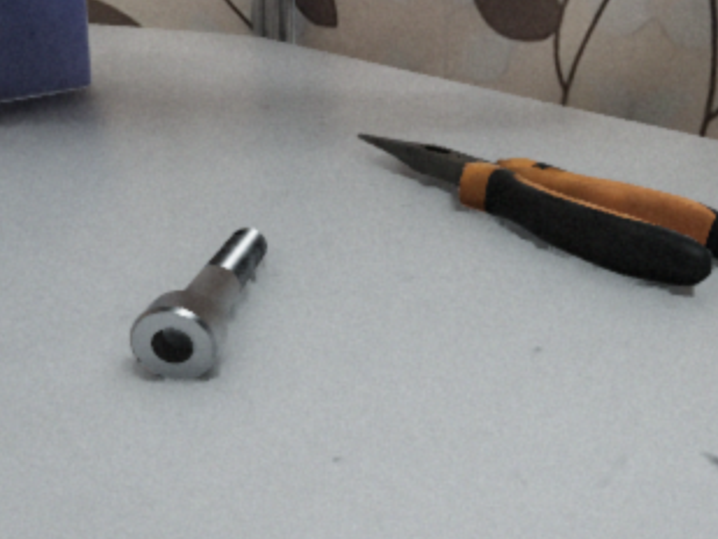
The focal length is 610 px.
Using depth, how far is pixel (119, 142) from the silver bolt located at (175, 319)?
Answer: About 6.9 in.
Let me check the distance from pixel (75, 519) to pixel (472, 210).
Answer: About 6.4 in.
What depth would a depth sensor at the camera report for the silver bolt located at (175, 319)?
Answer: About 4.3 in.
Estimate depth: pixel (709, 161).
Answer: About 13.7 in.
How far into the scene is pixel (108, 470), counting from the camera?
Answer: About 3.6 in.
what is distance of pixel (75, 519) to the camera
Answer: About 3.3 in.
